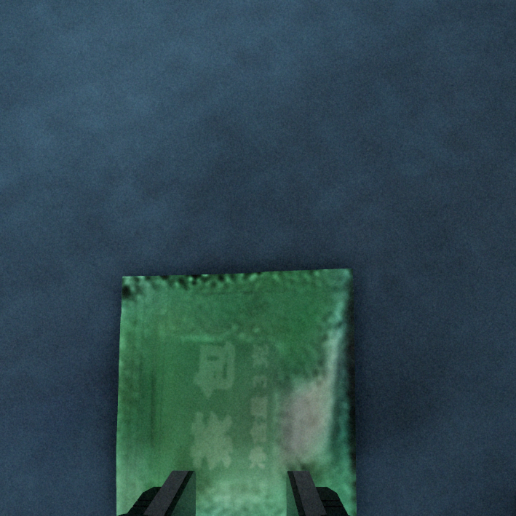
How would the gripper need to translate, in its own coordinates, for its tips to touch the point at (x=188, y=420)?
[A] left: 1.9 cm, then up: 2.2 cm, then forward: 2.4 cm
[B] left: 1.9 cm, then down: 2.2 cm, then forward: 2.4 cm
A
From the fingertips, how far forward (along the gripper axis) is the point at (x=134, y=499)?
[A] 3.1 cm
[B] 1.5 cm
[C] 0.3 cm
[D] 0.7 cm
A
What lateral offset separates the point at (x=134, y=499) from the gripper's fingertips?
[A] left: 3.9 cm
[B] right: 3.9 cm
A
